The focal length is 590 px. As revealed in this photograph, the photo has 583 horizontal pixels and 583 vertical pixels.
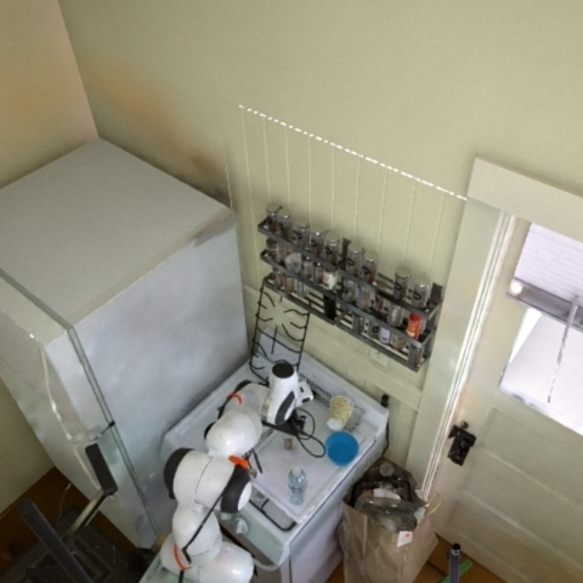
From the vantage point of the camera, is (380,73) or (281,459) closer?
(380,73)

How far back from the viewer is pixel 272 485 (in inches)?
80.36

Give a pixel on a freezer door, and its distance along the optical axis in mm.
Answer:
(5, 307), 1689 mm

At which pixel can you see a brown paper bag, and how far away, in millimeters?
(368, 572), 2109 millimeters

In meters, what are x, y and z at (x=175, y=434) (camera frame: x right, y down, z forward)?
(-0.430, 0.527, 2.233)

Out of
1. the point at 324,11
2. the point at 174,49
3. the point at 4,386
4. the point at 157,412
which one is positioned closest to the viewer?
the point at 324,11

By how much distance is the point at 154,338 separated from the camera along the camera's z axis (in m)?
1.96

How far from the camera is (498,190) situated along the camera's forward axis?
4.250ft

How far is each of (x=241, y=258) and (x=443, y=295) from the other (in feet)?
2.86

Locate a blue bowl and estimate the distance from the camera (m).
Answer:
(341, 453), 2.112 m

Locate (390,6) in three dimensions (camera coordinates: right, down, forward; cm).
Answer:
(20.8, -59.9, 121.7)

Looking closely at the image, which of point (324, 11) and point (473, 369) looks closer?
point (324, 11)

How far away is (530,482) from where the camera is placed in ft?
6.93

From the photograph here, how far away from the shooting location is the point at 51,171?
2134 millimetres

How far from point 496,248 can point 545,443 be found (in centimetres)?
85.2

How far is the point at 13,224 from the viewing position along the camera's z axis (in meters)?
1.94

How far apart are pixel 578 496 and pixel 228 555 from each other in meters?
1.21

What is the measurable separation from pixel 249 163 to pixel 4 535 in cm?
226.7

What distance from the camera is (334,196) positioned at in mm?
1691

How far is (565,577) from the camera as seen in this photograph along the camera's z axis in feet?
7.79
